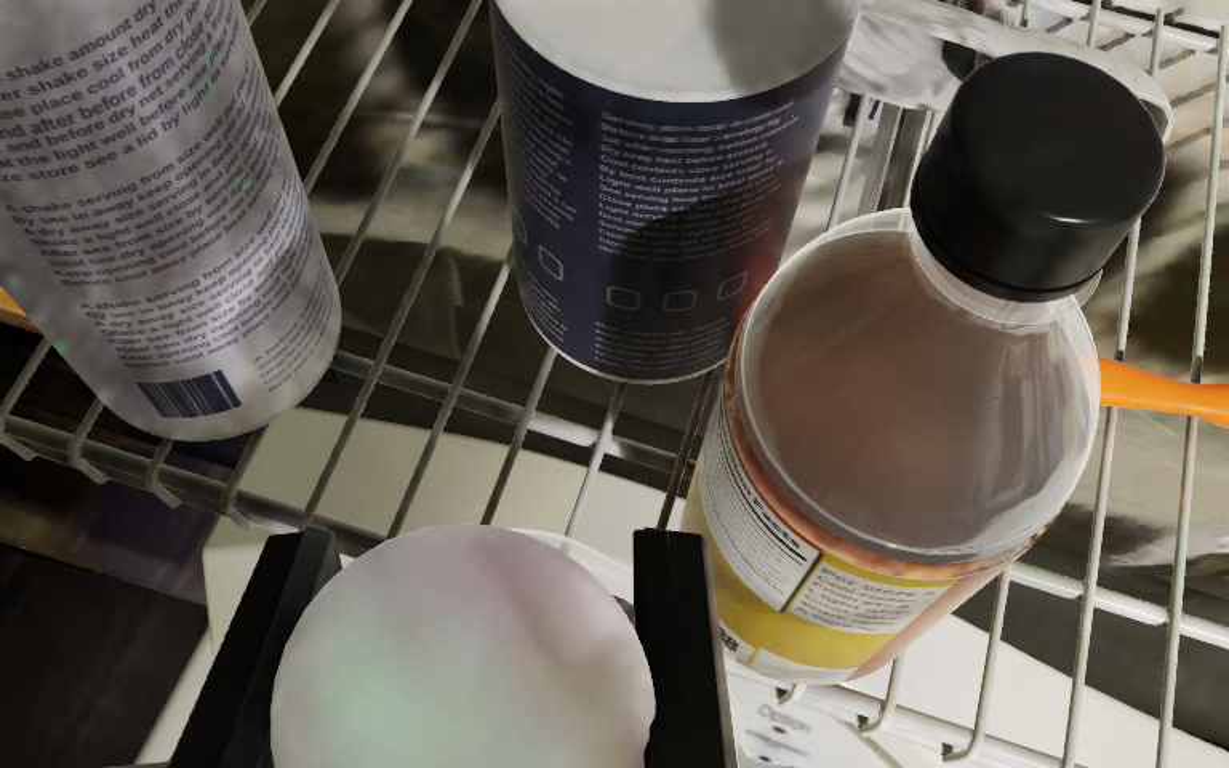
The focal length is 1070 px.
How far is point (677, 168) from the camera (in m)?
0.236
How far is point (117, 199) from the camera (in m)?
0.219
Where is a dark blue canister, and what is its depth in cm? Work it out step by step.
Position in the image: (674, 274)
Edge pixels: (509, 205), (787, 238)
Apparent size = √((787 − 509)² + (238 − 205)²) = 280 px
Actual size ≈ 7.6 cm
Depth = focal length × actual size ÷ apparent size = 1070 × 7.6 ÷ 280 = 29.0 cm
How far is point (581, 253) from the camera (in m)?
0.276
